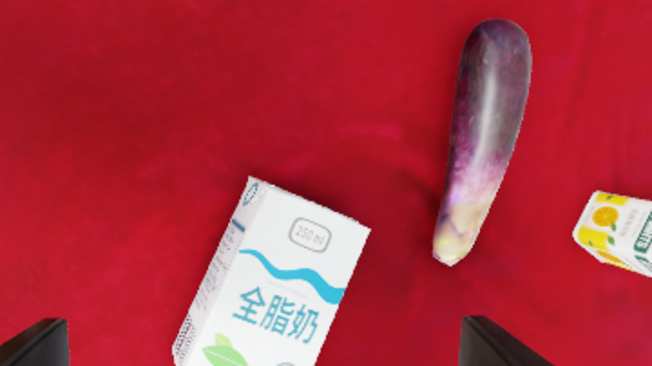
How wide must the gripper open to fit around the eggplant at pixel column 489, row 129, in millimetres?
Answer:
It's about 38 mm across.
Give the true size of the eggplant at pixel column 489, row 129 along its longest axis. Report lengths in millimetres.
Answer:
It comes to about 148 mm.
